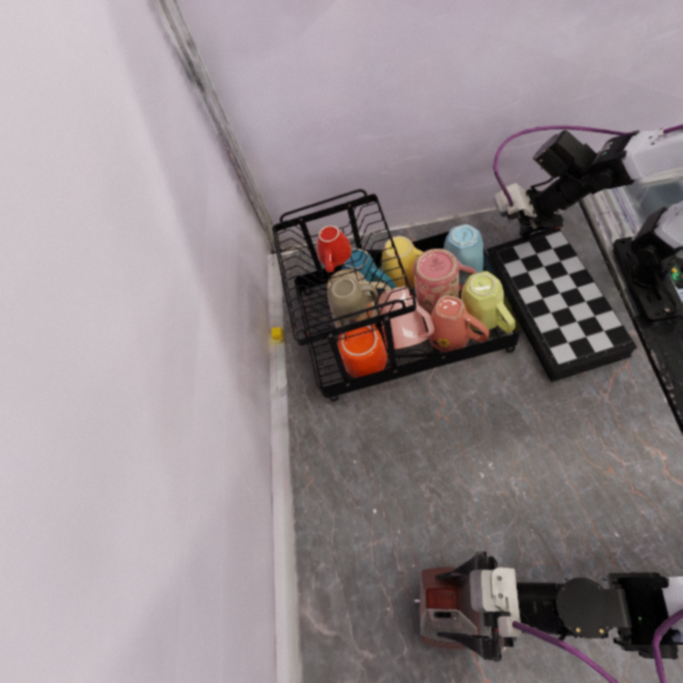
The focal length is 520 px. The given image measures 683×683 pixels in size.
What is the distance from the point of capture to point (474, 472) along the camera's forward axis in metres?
0.94

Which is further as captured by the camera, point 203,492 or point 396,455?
point 396,455

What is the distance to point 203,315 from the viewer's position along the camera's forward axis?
0.80 m

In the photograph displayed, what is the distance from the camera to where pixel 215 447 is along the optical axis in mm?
760

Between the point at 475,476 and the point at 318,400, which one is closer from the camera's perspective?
the point at 475,476

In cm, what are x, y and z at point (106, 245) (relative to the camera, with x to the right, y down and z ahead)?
(-25.2, -10.2, 55.7)

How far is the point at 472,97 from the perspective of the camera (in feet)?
3.32

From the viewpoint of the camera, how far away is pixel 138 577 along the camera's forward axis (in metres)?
0.51

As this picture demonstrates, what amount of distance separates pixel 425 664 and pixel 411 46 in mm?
1027

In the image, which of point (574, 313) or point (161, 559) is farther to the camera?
point (574, 313)

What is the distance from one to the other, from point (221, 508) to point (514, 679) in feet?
1.68

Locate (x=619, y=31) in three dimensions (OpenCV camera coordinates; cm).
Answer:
(49.4, -55.1, 92.2)

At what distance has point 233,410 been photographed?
864 mm

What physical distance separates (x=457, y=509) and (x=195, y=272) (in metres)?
0.60

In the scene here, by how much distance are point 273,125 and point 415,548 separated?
0.83 meters

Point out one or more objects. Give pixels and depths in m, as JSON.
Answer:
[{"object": "small orange red cup", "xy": [334, 248], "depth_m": 0.935}, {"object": "black dish rack", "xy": [385, 376], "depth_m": 1.004}, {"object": "salmon pink cup", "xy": [455, 313], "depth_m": 0.955}, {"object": "beige cup", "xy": [350, 301], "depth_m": 0.864}]

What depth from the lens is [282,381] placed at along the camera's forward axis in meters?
1.10

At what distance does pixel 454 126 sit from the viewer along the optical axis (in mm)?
1065
